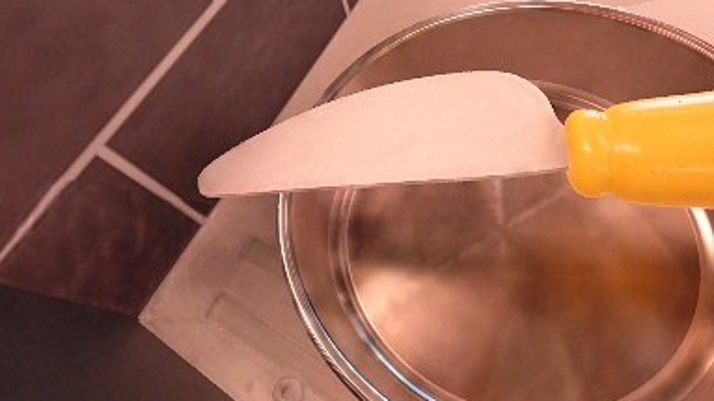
0.13 metres: is point [651, 377] farther than that from the camera? Answer: no
0.04 metres: is point [23, 262] farther than that from the camera? Answer: yes
0.2 metres: is point [672, 64] farther than that from the camera? Answer: no
0.2 metres: is point [584, 222] farther than that from the camera? Answer: no
0.03 metres: is point [15, 109] farther than that from the camera? Answer: yes
0.058 metres: is point [377, 152] farther than that from the camera? Answer: yes
what is distance between point [15, 109] and point [377, 152] Answer: about 0.068 metres
